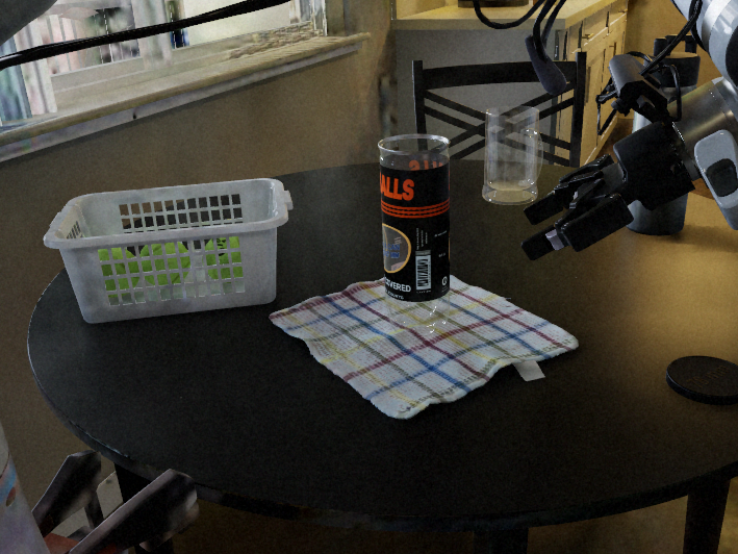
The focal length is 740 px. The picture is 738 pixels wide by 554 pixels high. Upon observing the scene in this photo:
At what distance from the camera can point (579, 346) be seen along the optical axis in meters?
0.81

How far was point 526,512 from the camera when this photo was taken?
57.5cm

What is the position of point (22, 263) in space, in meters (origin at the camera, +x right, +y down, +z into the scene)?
(-0.654, -0.025, 1.408)

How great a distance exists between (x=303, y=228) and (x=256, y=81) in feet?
3.24

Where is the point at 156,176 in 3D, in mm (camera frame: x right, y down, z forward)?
(-490, -232, 1720)

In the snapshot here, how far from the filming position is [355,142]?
2662mm

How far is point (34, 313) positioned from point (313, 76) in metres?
1.56

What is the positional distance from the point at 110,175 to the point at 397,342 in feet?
3.29

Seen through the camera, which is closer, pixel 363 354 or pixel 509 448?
pixel 509 448

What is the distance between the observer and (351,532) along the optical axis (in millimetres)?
1624

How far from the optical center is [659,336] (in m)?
0.82

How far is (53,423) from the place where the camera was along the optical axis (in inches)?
60.12

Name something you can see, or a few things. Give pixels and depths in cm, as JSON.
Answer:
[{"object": "black round lid", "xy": [719, 389], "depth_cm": 70.1}, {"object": "clear tennis ball can", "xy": [412, 185], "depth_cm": 75.2}, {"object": "black chair", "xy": [503, 71], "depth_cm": 195.4}, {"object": "white checkered cloth", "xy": [468, 347], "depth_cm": 80.6}, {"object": "white plastic basket", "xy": [104, 228], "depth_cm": 103.4}, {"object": "clear mug", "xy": [525, 160], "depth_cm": 122.3}]

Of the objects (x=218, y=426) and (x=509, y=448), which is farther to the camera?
(x=218, y=426)

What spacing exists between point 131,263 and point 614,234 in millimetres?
690

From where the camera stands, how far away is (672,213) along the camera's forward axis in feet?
3.52

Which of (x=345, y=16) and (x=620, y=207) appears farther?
(x=345, y=16)

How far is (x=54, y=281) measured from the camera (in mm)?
1041
